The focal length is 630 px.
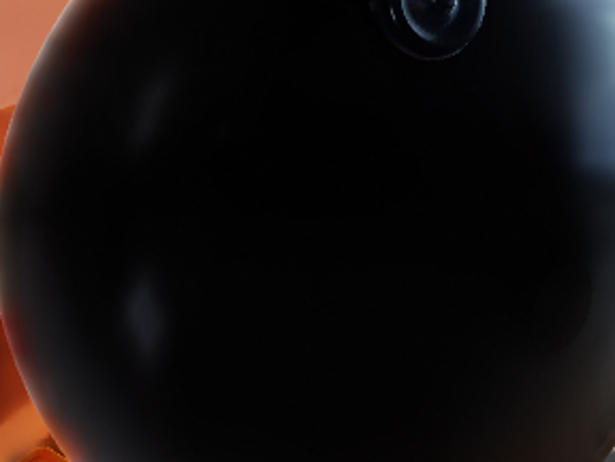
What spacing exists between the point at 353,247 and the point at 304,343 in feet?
0.073

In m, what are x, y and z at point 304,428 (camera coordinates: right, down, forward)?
(-0.002, 0.043, 0.134)

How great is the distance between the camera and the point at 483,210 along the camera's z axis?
0.438 ft

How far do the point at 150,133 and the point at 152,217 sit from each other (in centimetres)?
1.6

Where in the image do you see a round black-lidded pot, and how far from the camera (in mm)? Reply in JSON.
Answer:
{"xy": [417, 185], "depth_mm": 127}

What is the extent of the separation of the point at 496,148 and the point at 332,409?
0.223 ft

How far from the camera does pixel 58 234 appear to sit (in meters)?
0.129

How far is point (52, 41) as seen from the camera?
0.142 m

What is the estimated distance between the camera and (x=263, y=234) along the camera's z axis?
12.2 centimetres

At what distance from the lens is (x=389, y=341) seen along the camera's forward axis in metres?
0.133

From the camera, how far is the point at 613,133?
150 mm

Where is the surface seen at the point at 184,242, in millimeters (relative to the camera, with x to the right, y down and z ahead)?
(-24, 2, 122)

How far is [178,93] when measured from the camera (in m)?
0.120

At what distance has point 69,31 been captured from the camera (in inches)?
5.38

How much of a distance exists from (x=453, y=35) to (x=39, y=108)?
3.66 inches
